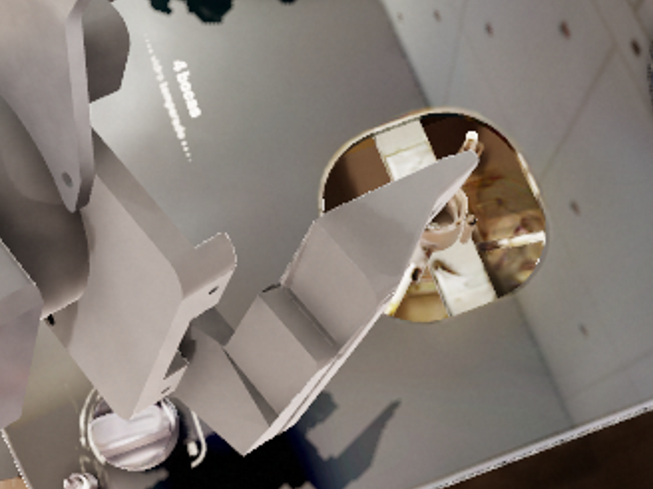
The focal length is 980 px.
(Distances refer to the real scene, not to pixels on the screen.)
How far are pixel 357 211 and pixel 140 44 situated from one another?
0.396 m

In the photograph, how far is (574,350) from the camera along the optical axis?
502mm

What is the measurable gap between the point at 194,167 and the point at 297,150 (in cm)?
5.8

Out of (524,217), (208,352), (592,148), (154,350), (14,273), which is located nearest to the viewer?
(14,273)

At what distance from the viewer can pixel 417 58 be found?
0.548 m

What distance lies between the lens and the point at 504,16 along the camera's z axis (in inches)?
21.77

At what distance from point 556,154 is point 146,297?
385mm

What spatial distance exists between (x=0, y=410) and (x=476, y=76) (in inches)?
15.75

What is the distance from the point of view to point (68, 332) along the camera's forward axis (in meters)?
0.220

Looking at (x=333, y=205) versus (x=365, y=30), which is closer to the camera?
(x=365, y=30)

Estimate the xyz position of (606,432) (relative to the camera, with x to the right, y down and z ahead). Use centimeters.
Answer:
(36.9, 24.9, 132.8)

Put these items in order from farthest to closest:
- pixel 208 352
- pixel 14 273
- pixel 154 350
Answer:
pixel 208 352
pixel 154 350
pixel 14 273

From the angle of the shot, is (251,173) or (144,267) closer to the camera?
(144,267)

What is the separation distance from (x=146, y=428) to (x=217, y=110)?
0.183 meters

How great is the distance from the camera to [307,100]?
544mm

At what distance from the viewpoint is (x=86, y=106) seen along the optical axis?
0.544 feet

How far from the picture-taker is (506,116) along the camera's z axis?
53.7cm

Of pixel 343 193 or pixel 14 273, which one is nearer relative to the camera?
pixel 14 273

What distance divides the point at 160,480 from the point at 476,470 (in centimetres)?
15.7

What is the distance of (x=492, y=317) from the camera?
508 mm

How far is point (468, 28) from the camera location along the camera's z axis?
55.2 cm

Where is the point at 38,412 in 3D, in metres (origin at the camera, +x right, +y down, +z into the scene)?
(-0.149, 0.088, 0.502)

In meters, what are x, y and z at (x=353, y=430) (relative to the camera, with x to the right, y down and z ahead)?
(0.013, 0.093, 0.495)
